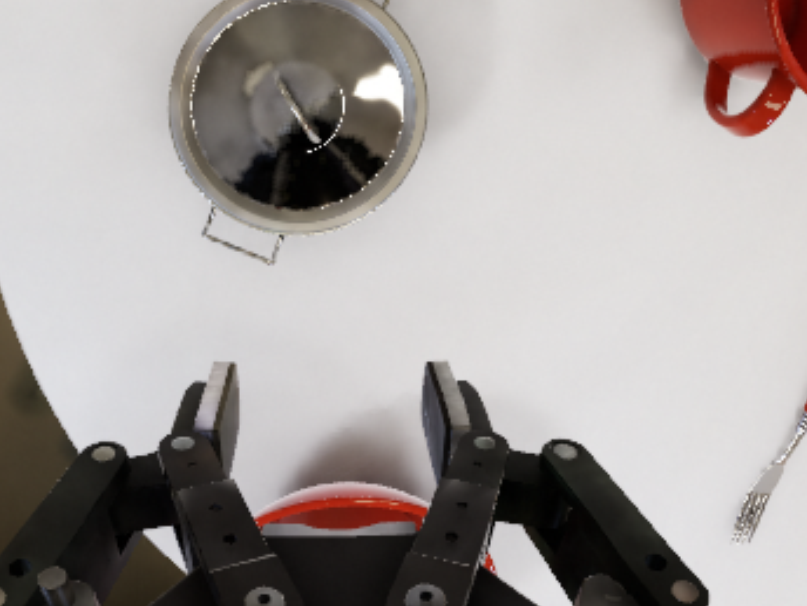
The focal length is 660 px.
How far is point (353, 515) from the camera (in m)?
0.33
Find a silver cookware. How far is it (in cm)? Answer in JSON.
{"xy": [310, 130], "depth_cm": 23.8}
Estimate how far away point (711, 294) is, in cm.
31.6
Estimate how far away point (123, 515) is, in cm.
13.8
